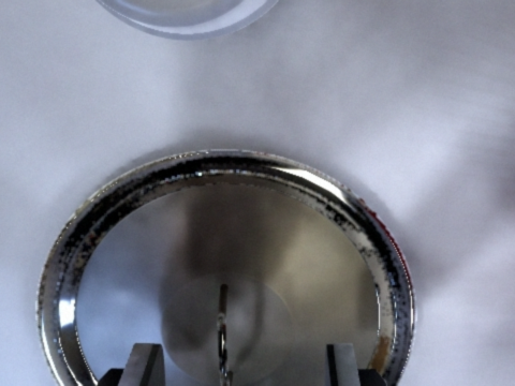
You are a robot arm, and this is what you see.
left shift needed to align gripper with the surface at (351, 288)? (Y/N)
N
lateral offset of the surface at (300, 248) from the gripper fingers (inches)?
0.6 in right or so.
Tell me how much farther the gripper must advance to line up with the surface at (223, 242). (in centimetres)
Around 0.9 cm forward.
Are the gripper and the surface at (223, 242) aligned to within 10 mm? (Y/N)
N
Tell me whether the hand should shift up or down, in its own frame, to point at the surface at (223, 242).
It's up in the gripper's frame.
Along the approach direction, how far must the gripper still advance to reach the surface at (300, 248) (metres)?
Something like 0.010 m.
